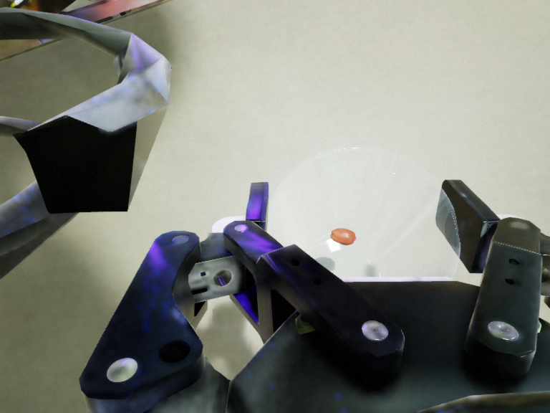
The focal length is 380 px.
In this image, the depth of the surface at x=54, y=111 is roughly 11.4 inches.
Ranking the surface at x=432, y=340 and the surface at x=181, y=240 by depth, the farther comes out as the surface at x=181, y=240.
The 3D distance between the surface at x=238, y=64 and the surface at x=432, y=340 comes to 10.4 inches.
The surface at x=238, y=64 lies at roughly 11.7 inches from the camera.
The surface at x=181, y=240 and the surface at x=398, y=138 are 8.4 inches apart.
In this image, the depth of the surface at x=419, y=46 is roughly 11.9 inches.
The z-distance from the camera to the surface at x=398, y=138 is 11.2 inches.
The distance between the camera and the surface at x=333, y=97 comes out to 11.5 inches.
